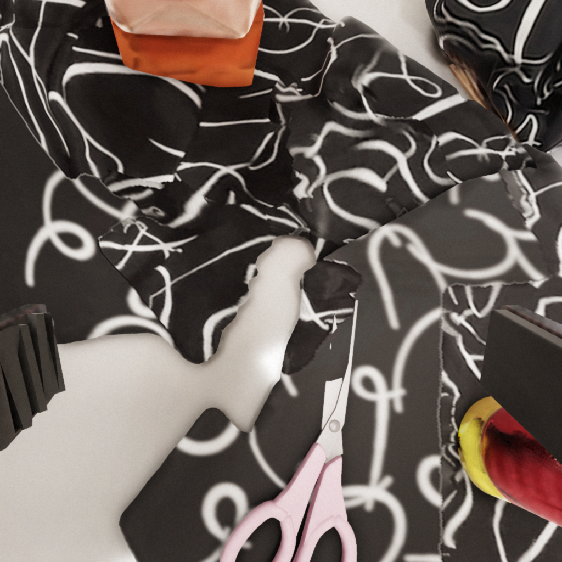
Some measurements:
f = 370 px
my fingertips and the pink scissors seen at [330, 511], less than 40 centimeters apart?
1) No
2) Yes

2

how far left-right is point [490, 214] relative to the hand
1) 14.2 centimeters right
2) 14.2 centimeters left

1

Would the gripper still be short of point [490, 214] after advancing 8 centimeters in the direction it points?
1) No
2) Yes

2

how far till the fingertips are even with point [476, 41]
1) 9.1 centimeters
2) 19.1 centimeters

2

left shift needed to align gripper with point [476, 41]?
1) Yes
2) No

2

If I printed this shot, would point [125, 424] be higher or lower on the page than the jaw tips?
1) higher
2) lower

2

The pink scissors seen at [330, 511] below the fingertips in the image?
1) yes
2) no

1

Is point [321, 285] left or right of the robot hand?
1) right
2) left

1

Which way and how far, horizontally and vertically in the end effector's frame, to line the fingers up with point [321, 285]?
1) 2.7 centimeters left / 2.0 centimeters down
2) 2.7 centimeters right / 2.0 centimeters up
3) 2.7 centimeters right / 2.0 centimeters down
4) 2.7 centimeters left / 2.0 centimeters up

3

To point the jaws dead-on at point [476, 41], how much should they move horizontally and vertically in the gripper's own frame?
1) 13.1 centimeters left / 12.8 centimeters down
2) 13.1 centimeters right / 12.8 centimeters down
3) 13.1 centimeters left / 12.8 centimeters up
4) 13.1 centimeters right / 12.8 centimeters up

4

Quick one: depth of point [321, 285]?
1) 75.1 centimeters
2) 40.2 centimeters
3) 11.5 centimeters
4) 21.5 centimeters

4

